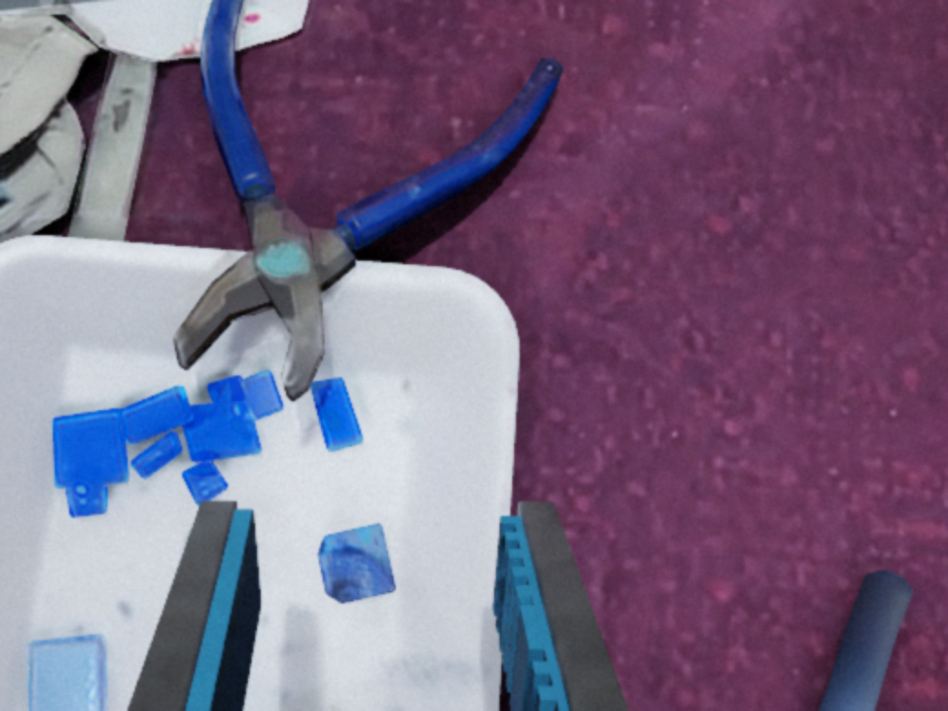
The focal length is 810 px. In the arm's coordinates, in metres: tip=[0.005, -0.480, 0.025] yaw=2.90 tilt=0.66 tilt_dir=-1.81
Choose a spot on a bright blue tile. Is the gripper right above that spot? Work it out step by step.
Bright blue tile: pixel (101, 447)
Spot straight below the gripper: (377, 536)
Offset right in the picture ≈ -0.078 m
Offset up in the picture ≈ 0.025 m
Picture right, in the arm's axes = (cos(yaw), sin(yaw)) = (cos(2.90), sin(2.90)) = (-0.971, 0.239)
Picture up, in the arm's axes = (-sin(yaw), cos(yaw)) = (-0.239, -0.971)
Move = offset right × picture right + offset up × picture up = -0.078 × (-0.971, 0.239) + 0.025 × (-0.239, -0.971) = (0.070, -0.043) m
Target = tip + move = (0.005, -0.480) + (0.070, -0.043) = (0.075, -0.523) m
Distance to move = √(0.070² + (-0.043)²) = 0.082 m
Lined up (within 0.02 m)? 0.082 ≥ 0.02, so no
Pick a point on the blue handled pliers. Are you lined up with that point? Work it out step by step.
Blue handled pliers: pixel (278, 274)
Spot straight below the gripper: (377, 536)
Offset right in the picture ≈ -0.026 m
Offset up in the picture ≈ 0.069 m
Picture right, in the arm's axes = (cos(yaw), sin(yaw)) = (cos(2.90), sin(2.90)) = (-0.971, 0.239)
Picture up, in the arm's axes = (-sin(yaw), cos(yaw)) = (-0.239, -0.971)
Move = offset right × picture right + offset up × picture up = -0.026 × (-0.971, 0.239) + 0.069 × (-0.239, -0.971) = (0.009, -0.073) m
Target = tip + move = (0.005, -0.480) + (0.009, -0.073) = (0.014, -0.553) m
Distance to move = √(0.009² + (-0.073)²) = 0.074 m
Lined up (within 0.02 m)? 0.074 ≥ 0.02, so no
